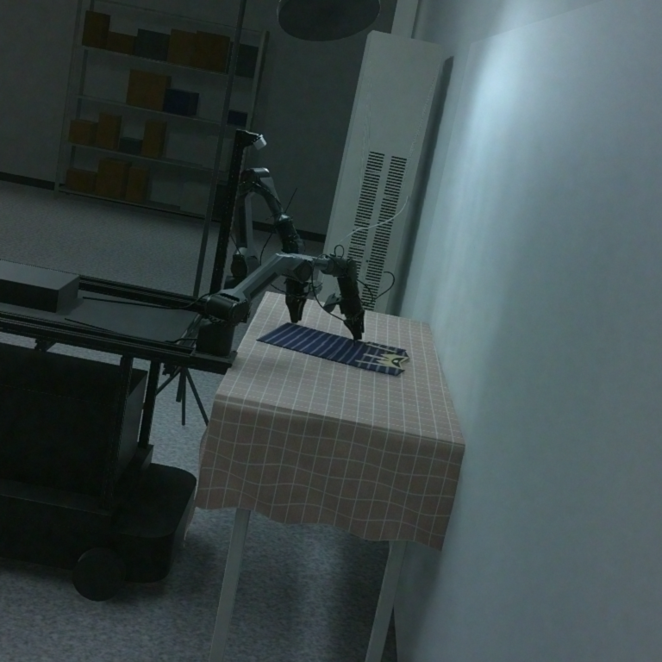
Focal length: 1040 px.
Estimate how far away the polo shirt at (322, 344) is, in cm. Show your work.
Real size ≈ 40.6 cm
Endpoints: (269, 332), (401, 363)
Apparent size = √((401 − 269)² + (363 − 332)²) = 136 px
Depth = focal length × real size ÷ apparent size = 1040 × 40.6 ÷ 136 = 310.5 cm
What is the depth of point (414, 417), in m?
2.585
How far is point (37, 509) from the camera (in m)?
2.873
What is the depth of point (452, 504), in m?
2.477
